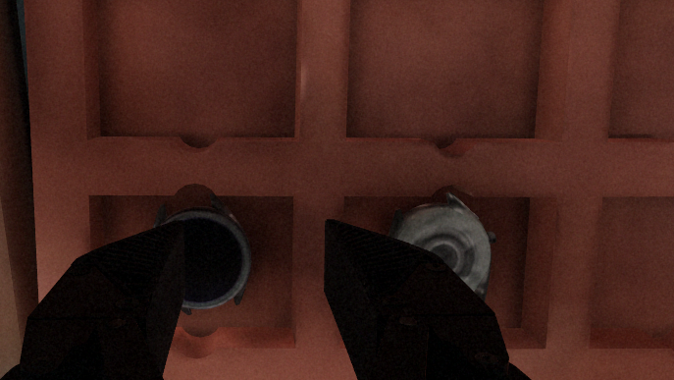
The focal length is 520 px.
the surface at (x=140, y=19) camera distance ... 7.5 inches
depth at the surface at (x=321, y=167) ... 7.7 inches
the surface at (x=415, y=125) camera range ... 8.5 inches
